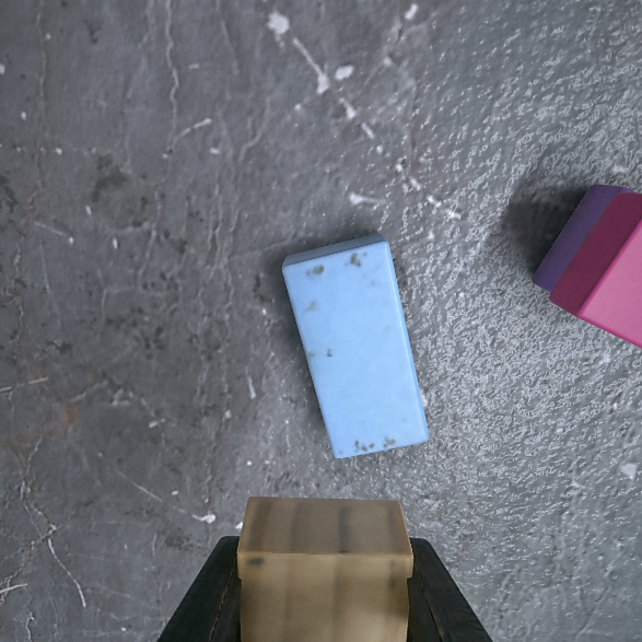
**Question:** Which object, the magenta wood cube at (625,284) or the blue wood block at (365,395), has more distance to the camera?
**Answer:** blue wood block

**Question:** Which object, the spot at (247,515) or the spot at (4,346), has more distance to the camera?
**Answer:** spot at (4,346)

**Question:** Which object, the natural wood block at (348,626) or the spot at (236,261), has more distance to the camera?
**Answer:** spot at (236,261)

